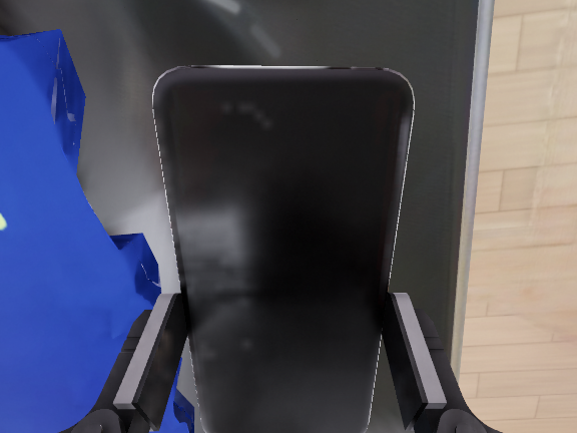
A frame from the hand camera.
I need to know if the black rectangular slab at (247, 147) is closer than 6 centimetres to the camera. No
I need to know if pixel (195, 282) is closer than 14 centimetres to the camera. Yes
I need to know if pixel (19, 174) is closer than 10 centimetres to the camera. No
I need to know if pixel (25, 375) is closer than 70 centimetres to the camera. Yes
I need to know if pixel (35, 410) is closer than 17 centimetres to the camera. No
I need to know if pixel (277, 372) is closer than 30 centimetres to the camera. Yes
